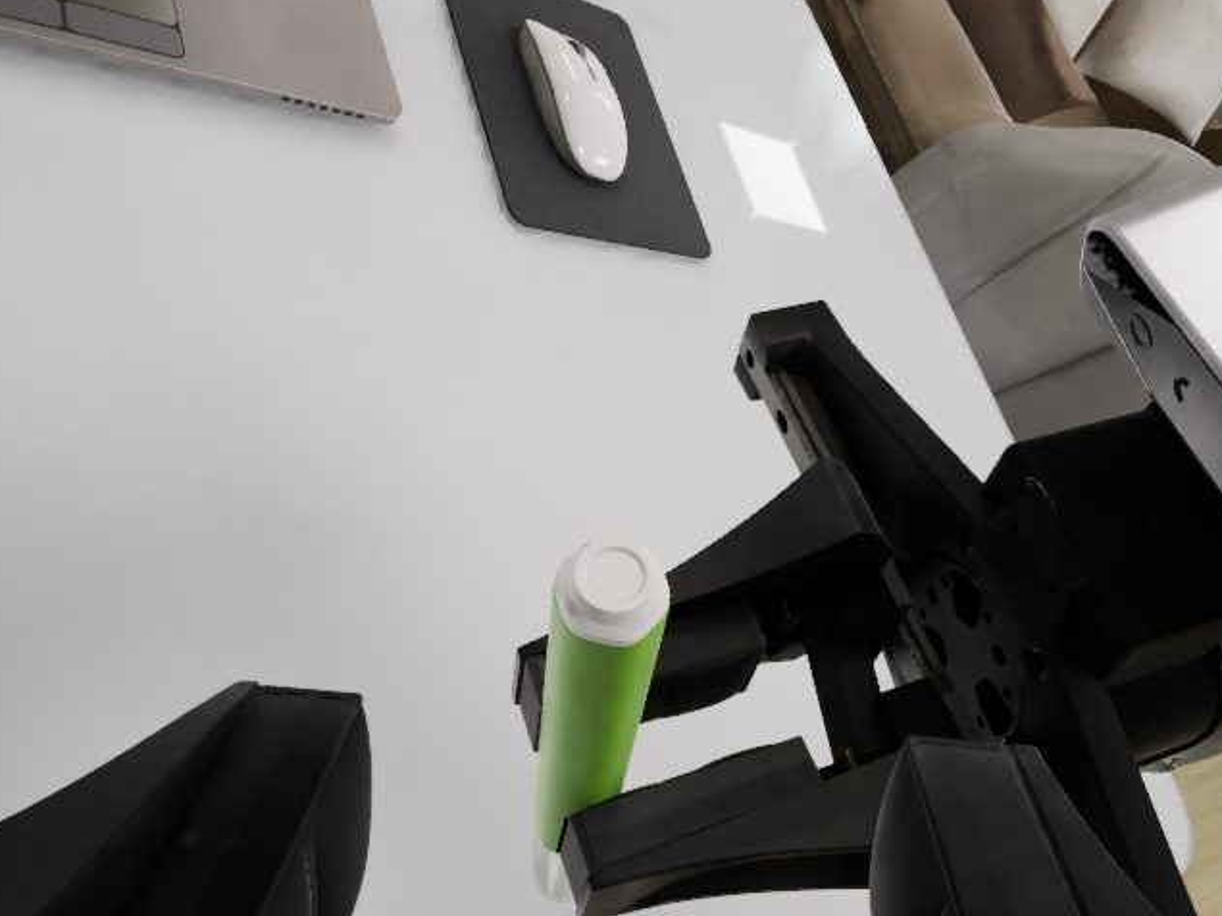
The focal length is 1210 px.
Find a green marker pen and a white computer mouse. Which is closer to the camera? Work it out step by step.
Green marker pen: at (593, 747), depth ≈ 17.3 cm
White computer mouse: at (585, 102), depth ≈ 68.4 cm
Depths: 17.3 < 68.4
Closer: green marker pen
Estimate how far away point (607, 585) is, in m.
0.15
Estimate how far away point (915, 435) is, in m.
0.23
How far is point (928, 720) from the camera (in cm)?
20.8
